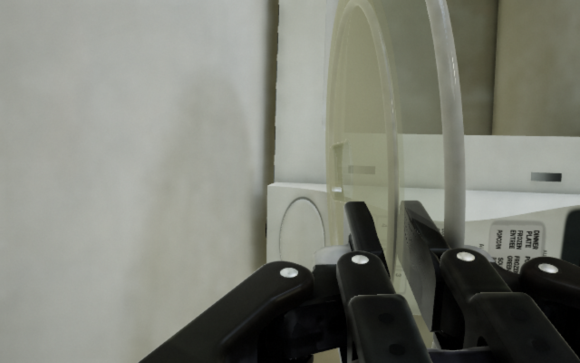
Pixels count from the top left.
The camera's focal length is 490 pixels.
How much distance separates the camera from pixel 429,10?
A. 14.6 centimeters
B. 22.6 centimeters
A
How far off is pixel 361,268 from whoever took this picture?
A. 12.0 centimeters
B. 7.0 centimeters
A
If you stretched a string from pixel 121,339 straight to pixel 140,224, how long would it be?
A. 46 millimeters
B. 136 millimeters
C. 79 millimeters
A
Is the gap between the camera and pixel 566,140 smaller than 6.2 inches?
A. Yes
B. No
B
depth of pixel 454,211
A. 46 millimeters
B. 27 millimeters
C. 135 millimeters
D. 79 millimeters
C
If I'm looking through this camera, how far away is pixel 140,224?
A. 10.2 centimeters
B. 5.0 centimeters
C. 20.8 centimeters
C
